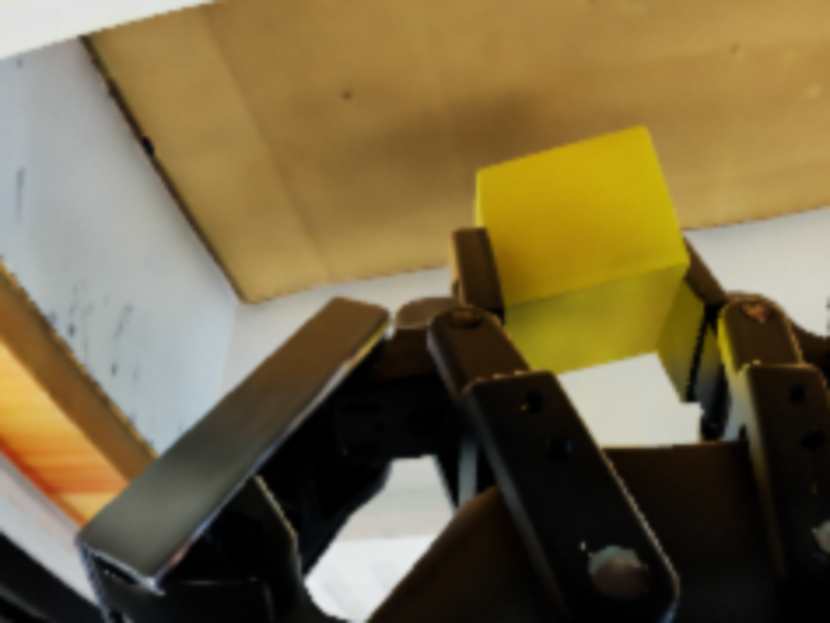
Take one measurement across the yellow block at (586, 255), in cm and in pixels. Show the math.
Actual size ~ 4.7 cm
Edges: (558, 147), (614, 359)
Apparent size = sqrt((614 - 558)**2 + (359 - 147)**2) = 219 px
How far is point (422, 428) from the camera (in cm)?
12.2
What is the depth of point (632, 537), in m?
0.074
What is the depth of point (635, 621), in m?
0.065
